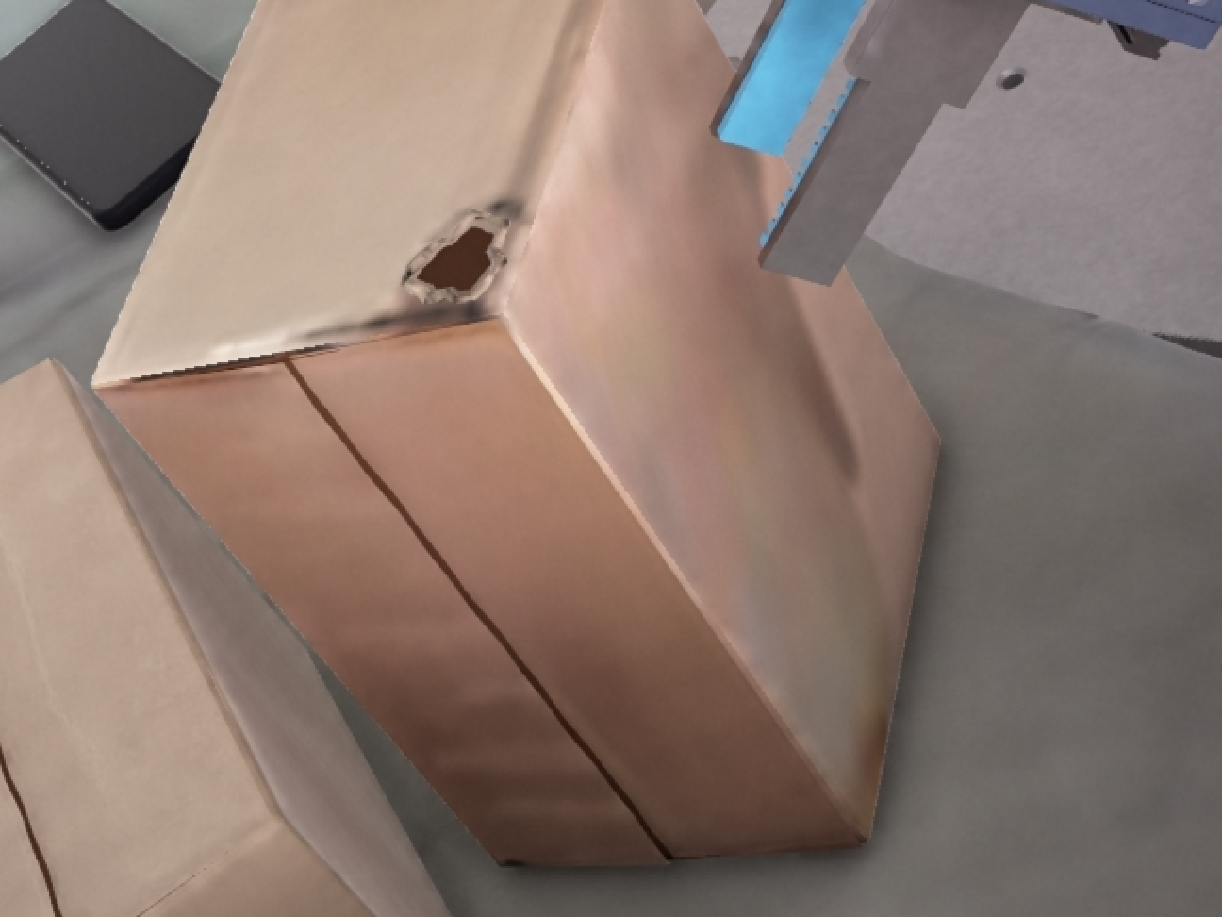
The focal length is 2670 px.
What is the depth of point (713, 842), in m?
0.702
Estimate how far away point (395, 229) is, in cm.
59.7
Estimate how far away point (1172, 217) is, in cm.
94.4
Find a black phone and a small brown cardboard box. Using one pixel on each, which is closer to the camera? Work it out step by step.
Black phone: at (57, 110), depth ≈ 112.8 cm
Small brown cardboard box: at (483, 259), depth ≈ 57.3 cm
Depths: 57.3 < 112.8
Closer to the camera: small brown cardboard box
